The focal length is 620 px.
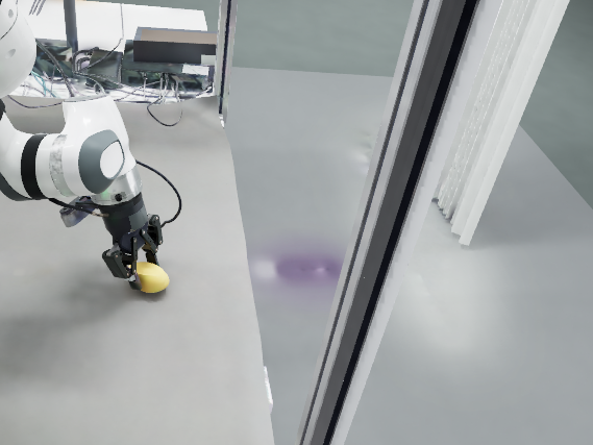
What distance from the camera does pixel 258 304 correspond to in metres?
2.19

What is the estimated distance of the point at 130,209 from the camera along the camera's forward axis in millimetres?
1060

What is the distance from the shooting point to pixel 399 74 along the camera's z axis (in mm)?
426

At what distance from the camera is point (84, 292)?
113.9cm

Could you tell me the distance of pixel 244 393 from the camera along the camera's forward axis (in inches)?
40.35

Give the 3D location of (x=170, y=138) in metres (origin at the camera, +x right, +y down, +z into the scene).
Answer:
(-0.319, -0.213, 1.586)

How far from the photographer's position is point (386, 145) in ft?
1.49

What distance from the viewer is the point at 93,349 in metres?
1.04

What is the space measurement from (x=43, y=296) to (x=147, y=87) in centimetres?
84.6

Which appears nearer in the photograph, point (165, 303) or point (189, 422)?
point (189, 422)

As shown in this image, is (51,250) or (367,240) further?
(51,250)

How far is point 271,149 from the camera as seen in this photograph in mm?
3000

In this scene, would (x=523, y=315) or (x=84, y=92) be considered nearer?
(x=84, y=92)

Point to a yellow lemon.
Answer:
[153, 277]

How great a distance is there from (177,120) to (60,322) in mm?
736

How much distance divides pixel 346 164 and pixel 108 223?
2.03m

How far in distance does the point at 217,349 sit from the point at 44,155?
0.43 metres

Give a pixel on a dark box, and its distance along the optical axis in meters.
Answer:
[152, 41], 1.761 meters

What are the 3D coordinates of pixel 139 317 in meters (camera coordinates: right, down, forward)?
(-0.280, 0.169, 1.114)
